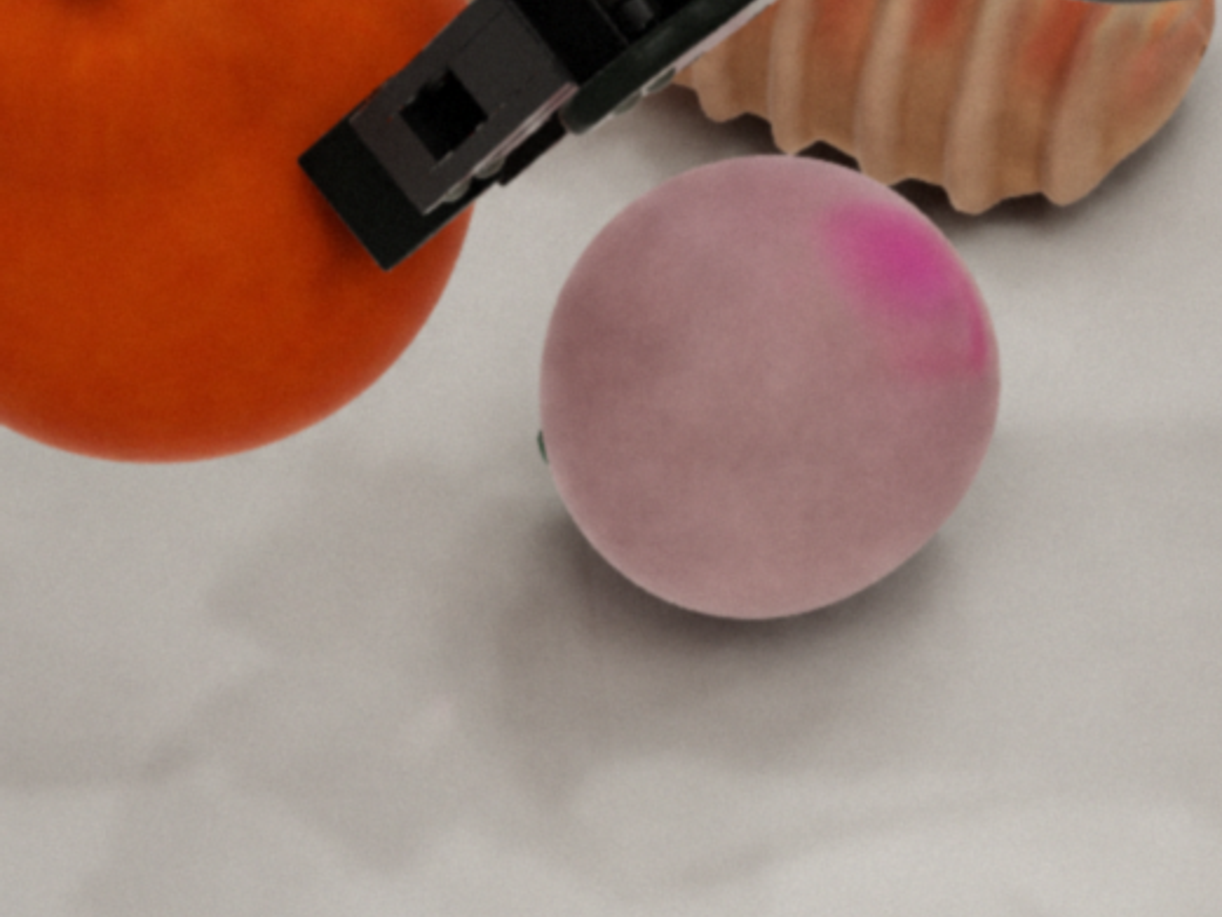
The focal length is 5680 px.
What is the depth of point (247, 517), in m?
0.837
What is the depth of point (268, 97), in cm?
70.9
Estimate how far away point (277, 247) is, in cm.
71.3
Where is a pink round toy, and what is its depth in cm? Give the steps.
Location: (761, 395)
Edges: (598, 552), (929, 220)
Size in pixels = √((929 - 598)² + (552 - 220)²) = 469 px
Real size ≈ 6.6 cm
Distance from the camera = focal length · real size / size in pixels = 5680 · 6.6 / 469 = 79.9 cm
